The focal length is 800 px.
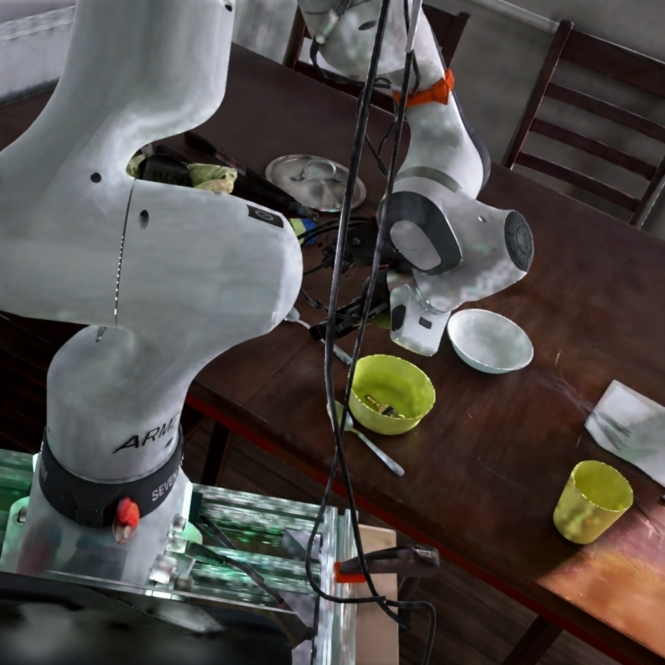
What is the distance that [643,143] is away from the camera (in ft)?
7.09

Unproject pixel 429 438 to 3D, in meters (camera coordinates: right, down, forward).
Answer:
(0.130, 0.142, 1.074)

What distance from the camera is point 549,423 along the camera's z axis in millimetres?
1154

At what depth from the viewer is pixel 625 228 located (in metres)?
1.67

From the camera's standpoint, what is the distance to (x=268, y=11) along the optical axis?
2.15m

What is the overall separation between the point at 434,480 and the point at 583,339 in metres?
0.46

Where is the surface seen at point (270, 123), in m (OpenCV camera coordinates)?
(-0.128, -0.433, 1.654)

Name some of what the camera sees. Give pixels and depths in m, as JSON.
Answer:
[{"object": "white dish", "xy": [488, 340], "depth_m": 1.262}, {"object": "yellow green bowl", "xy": [373, 377], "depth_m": 1.117}, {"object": "white napkin", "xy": [622, 432], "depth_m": 1.174}, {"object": "silver utensil", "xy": [384, 457], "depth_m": 1.022}, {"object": "chair", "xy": [611, 63], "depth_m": 2.037}, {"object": "yellow cup", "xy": [604, 490], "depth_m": 1.003}]

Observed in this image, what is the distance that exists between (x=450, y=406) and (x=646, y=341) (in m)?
0.45

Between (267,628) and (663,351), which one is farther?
(663,351)

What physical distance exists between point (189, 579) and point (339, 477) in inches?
12.56

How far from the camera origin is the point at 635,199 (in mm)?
2125

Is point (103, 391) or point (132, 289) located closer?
point (132, 289)

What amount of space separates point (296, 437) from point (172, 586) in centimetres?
33.5

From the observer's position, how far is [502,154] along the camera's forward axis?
236.3 cm

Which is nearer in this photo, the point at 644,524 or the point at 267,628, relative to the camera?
the point at 267,628

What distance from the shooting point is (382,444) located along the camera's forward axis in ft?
3.43

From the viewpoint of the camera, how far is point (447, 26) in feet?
6.28
